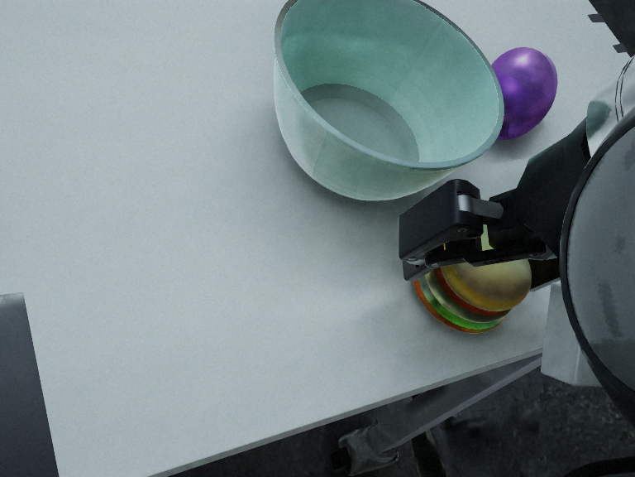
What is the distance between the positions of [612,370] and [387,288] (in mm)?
289

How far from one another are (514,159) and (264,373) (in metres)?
0.293

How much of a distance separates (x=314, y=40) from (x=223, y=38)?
0.079m

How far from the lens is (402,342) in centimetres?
41.4

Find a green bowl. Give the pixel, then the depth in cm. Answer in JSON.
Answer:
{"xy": [355, 97], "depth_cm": 50.9}

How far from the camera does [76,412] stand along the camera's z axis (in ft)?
1.088

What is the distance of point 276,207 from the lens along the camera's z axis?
17.21 inches

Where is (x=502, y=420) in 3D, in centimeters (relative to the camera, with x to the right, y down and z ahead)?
(37.8, 37.2, 132.3)

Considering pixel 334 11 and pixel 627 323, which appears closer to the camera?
pixel 627 323

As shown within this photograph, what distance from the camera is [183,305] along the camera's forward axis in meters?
0.380

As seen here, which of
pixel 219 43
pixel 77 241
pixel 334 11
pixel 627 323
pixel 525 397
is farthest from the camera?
pixel 525 397

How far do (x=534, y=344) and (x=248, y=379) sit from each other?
205 mm

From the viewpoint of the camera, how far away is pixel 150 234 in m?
0.397

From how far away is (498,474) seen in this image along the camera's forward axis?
125.8cm

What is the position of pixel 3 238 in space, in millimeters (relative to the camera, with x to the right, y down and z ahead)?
(-178, 0, 366)

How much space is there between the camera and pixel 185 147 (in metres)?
0.439

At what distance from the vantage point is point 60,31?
0.457 meters

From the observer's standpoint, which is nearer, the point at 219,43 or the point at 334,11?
the point at 334,11
